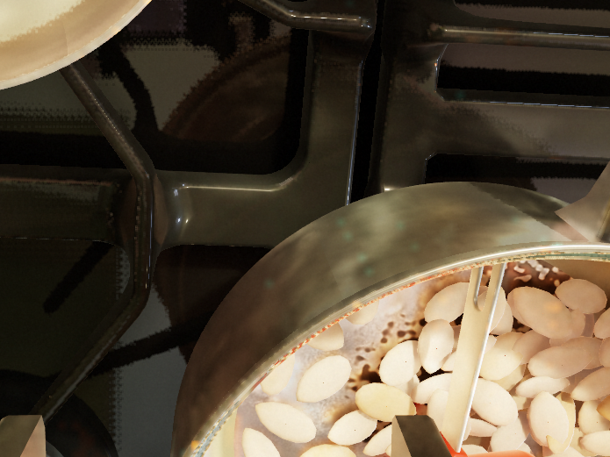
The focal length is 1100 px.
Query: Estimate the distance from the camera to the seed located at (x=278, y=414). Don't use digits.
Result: three hundred eighteen millimetres
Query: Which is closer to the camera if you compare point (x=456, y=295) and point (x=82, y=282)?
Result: point (x=456, y=295)
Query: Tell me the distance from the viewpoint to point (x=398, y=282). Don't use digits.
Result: two hundred nineteen millimetres
